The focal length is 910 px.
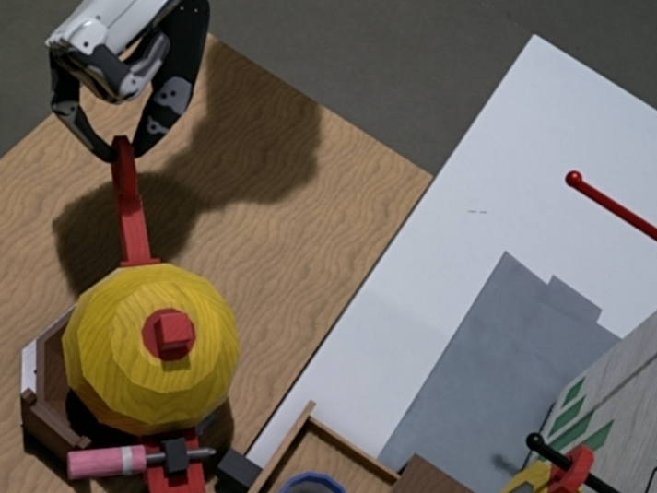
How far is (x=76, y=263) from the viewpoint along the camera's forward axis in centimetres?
64.6

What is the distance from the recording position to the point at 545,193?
801mm

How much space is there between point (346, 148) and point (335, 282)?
0.132 metres

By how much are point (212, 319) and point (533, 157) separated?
40.8cm

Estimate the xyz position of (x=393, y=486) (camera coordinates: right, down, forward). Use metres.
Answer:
(0.043, 0.159, 0.601)

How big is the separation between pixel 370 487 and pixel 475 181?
301 millimetres

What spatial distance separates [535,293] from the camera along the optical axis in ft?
2.426

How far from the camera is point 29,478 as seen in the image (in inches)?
22.02

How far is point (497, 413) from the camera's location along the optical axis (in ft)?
2.199

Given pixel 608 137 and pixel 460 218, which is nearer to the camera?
pixel 460 218

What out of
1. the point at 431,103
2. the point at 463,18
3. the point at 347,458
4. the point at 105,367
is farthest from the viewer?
the point at 463,18

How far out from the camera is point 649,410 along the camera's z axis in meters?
0.474

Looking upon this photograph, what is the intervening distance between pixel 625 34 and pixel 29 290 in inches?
74.62

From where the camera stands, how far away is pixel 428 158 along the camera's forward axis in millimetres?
1821

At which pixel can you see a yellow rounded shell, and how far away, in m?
(172, 357), 0.506 m

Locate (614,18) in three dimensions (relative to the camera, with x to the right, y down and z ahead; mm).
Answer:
(690, -549, 2217)

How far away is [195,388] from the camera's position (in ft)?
1.686

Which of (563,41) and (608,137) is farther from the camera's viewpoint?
(563,41)
